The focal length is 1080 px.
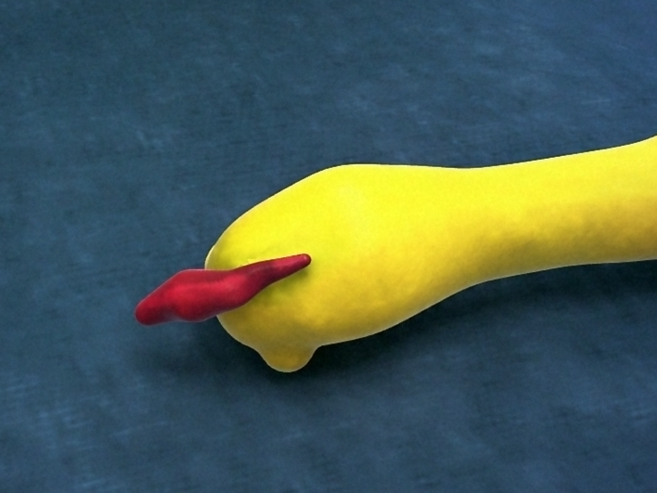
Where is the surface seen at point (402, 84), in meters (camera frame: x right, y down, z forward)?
(0.023, -0.050, 0.334)

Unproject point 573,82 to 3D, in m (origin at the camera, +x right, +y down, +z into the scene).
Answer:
(0.078, -0.052, 0.339)

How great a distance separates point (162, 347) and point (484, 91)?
0.470ft

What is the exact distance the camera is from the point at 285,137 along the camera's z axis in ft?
1.011

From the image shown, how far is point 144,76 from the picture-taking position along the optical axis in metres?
0.332

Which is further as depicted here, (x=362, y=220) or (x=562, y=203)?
(x=562, y=203)

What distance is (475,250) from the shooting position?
222 millimetres

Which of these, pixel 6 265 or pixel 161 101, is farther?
pixel 161 101

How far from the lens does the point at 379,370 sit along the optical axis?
0.779ft

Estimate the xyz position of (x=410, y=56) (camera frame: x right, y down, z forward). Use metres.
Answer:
(0.027, -0.062, 0.348)

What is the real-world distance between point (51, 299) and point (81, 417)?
0.038 metres

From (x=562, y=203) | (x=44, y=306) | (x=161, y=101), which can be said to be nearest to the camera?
(x=562, y=203)

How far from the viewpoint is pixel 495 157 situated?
0.304 meters

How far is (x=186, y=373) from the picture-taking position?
0.772 feet

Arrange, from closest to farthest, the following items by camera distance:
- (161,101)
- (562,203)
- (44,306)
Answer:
(562,203) < (44,306) < (161,101)

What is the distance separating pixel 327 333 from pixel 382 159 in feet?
0.317

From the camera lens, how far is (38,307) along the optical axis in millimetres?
250

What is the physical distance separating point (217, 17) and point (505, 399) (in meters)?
0.188

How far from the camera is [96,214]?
10.93 inches

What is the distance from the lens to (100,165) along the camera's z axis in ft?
0.967

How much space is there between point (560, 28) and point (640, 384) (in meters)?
0.168

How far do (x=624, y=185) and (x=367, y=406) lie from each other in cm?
7.4

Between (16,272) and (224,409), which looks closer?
(224,409)
